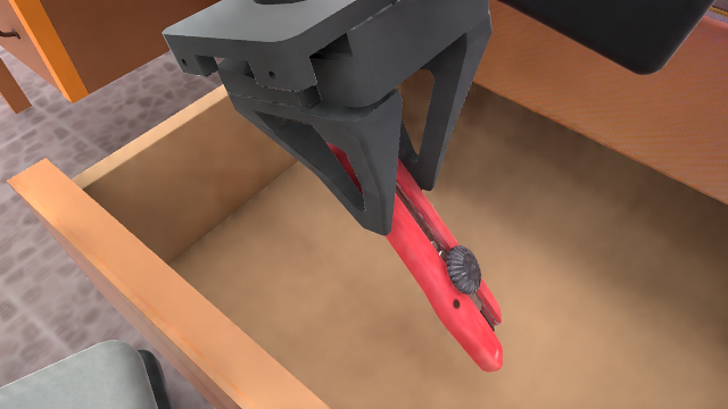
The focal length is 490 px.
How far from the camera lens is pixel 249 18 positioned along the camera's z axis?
13.7 centimetres

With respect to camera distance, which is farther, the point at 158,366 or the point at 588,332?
the point at 158,366

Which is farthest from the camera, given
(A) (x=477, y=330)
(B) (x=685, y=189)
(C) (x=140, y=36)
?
(C) (x=140, y=36)

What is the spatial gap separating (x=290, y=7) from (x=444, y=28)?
0.050 meters

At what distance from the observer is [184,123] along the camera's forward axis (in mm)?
252

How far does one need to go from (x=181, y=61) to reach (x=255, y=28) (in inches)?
1.53

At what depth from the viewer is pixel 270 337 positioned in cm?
27.5

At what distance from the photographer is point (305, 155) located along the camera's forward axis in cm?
18.7

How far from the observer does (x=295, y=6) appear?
0.135m

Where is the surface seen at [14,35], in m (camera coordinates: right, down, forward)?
(-0.564, -0.272, 0.784)

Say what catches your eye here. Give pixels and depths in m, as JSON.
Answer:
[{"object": "red utility knife", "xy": [443, 273], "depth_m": 0.213}]

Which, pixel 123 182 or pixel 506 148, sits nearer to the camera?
pixel 123 182

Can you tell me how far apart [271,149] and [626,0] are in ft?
0.852

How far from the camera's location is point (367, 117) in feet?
0.450

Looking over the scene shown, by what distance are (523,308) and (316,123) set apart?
7.91 inches

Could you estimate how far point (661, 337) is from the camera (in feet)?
0.925

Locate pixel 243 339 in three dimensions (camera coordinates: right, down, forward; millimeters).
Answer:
(-41, 46, 167)

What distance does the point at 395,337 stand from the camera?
27.7cm
